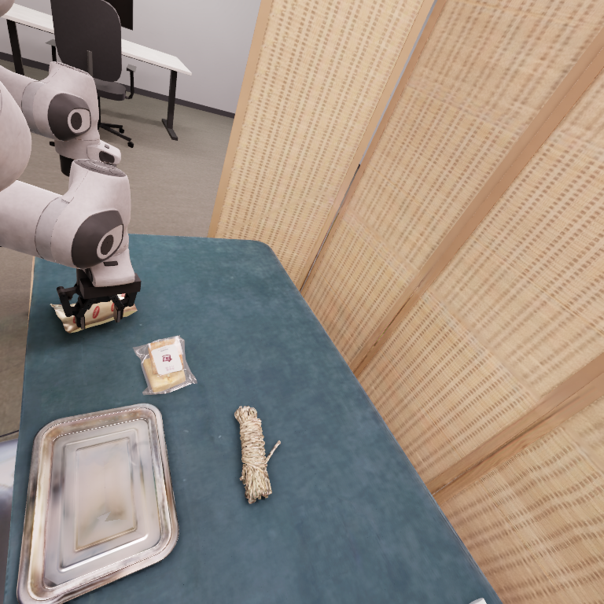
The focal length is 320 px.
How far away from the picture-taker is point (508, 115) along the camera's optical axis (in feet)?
2.746

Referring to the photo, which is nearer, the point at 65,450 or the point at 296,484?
the point at 65,450

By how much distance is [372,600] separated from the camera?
0.517m

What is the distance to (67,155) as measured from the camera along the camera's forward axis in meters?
0.722

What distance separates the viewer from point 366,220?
1.245 meters

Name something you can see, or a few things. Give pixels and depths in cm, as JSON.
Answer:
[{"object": "metal tray", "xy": [55, 561], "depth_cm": 43.2}, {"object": "plastic wrapped bread", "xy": [163, 354], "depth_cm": 67.0}]

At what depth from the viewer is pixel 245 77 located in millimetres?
1022

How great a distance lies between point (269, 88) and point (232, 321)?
0.777m

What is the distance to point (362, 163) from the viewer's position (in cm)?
124.0

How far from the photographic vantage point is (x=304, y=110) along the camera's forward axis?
3.600ft

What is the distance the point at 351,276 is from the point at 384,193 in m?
0.345

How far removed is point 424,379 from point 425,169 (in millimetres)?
688

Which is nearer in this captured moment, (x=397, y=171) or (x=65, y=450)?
(x=65, y=450)

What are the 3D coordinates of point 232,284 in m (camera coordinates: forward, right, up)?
(0.996, -0.217, 0.055)

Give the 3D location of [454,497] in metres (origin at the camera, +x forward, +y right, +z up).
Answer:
(1.009, 0.482, -0.616)

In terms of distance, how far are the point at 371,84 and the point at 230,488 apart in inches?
48.06

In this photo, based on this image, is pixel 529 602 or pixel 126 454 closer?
pixel 126 454

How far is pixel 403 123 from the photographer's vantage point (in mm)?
1089
